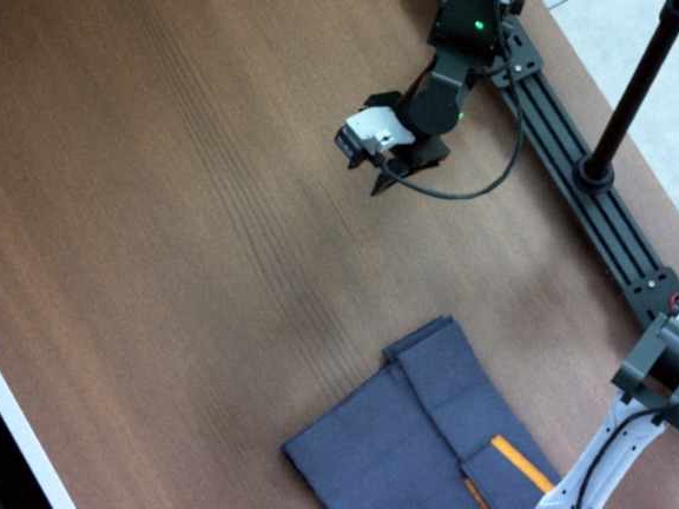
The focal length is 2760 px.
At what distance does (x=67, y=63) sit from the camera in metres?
3.398

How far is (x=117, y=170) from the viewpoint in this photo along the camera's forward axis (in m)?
3.356

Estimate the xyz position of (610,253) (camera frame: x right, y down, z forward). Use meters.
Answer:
(0.328, -0.001, 3.345)

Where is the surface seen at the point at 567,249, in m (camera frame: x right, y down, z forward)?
(0.279, -0.006, 3.368)

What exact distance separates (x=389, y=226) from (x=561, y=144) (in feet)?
0.776

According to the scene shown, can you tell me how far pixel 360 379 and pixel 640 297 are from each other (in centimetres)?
35.2

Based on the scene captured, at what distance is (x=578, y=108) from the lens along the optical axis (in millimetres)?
3431

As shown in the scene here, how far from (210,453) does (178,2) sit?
0.581 metres

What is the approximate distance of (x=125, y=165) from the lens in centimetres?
335.9

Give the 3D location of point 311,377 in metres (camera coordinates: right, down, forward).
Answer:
(-0.033, 0.147, 3.288)

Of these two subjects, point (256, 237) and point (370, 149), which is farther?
point (256, 237)

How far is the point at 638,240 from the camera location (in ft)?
11.002

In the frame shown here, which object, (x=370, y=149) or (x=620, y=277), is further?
(x=620, y=277)

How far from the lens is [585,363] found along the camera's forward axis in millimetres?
3321

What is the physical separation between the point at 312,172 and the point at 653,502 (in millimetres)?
575

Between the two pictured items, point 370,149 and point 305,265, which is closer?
point 370,149

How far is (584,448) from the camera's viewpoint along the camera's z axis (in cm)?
328.5

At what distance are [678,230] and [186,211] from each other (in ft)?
1.980

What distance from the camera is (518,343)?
10.901 feet

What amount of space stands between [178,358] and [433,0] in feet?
1.870

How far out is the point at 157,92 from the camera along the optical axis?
339.4cm
